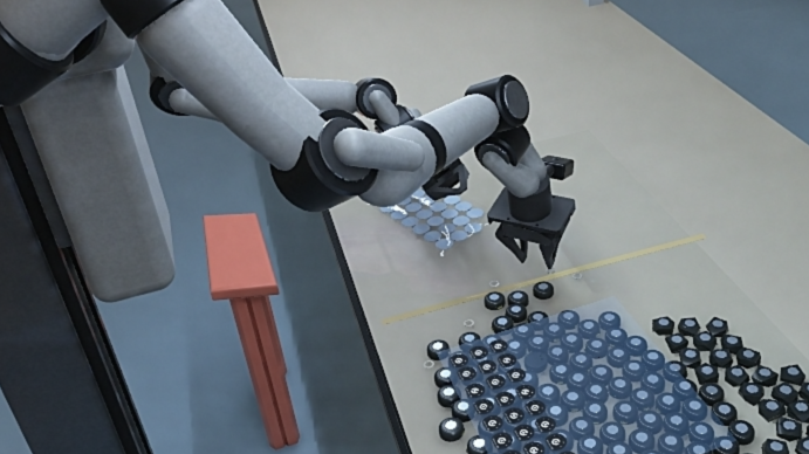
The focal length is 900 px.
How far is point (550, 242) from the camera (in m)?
1.145
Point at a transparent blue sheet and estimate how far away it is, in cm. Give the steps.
Location: (594, 403)
Opposite edges: (480, 438), (671, 362)
Size in pixels = √((671 − 480)² + (438 − 362)²) = 206 px
True size ≈ 25.6 cm
Distance = focal length × true size / size in pixels = 900 × 25.6 / 206 = 111.8 cm
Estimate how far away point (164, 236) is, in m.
1.024
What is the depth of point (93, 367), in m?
1.099
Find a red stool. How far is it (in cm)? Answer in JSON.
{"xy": [230, 272], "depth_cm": 182.0}
